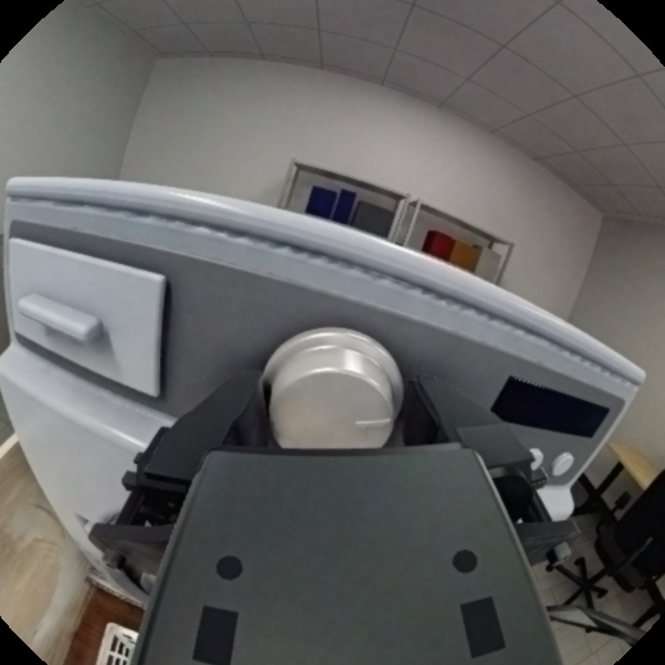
Distance of the spot at pixel <154, 349> from camera < 1.7 inches? Return a boolean.
False
does the washing machine soap drawer at <64, 305> sit further than 6.6 inches away from the lens
Return a boolean.
False
the spot at pixel <142, 308> vs the spot at pixel <78, 484>, which is further away
spot at pixel <78, 484>
which one closer to camera, the spot at pixel <58, 324> or the spot at pixel <235, 654>?
spot at pixel <235, 654>
Depth estimate for the spot at pixel <112, 355>, please. In inches, please. Just the number.
3.7
Could you estimate how far the spot at pixel <540, 455> is from the camera? In inches, please. Just the number.
4.6
Calculate the distance from the washing machine soap drawer at <64, 305> to the spot at pixel <540, 455>. In inches, please. Just the number.
9.0
Please estimate how far the spot at pixel <235, 654> lies from the spot at pixel <142, 308>. In inches, please. Just the number.
4.1
